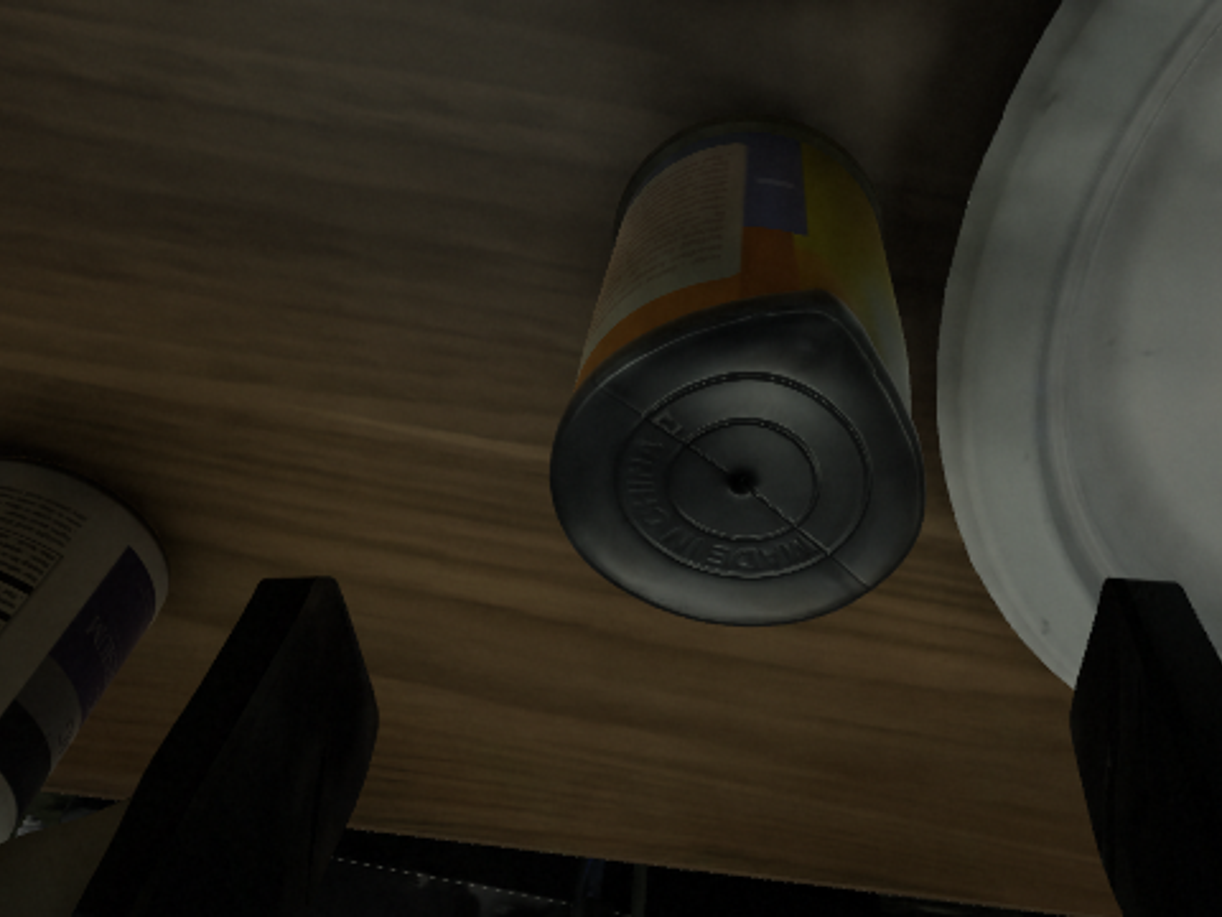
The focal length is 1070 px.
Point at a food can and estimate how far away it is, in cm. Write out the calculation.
Pixel: (777, 421)
Edge pixels: (570, 398), (905, 346)
Apparent size = sqrt((905 - 570)^2 + (398 - 346)^2) = 339 px
True size ≈ 4.1 cm
Distance from the camera = focal length * true size / apparent size = 1070 * 4.1 / 339 = 12.9 cm
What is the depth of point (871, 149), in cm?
16.6
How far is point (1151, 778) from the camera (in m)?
0.086
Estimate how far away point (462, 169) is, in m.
0.168
